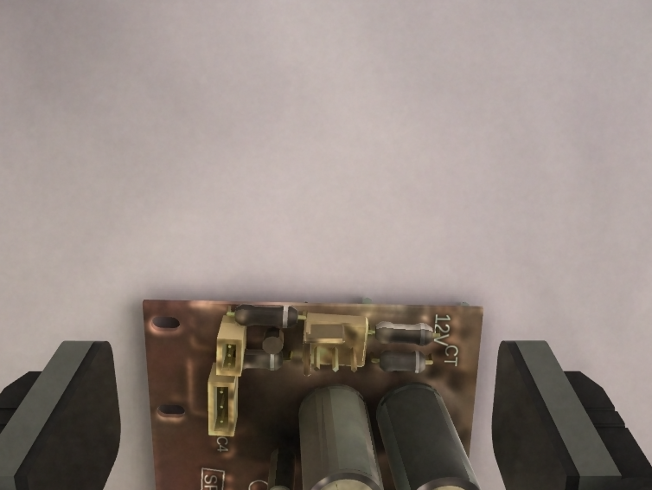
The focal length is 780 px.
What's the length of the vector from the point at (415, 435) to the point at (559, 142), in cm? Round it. 7 cm
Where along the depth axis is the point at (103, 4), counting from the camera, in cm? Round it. 16 cm
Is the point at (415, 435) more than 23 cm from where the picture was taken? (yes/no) No
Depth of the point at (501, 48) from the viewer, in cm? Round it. 16 cm
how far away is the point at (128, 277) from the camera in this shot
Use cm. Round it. 18 cm
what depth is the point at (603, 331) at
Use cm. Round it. 18 cm
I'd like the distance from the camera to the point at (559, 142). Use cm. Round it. 17 cm
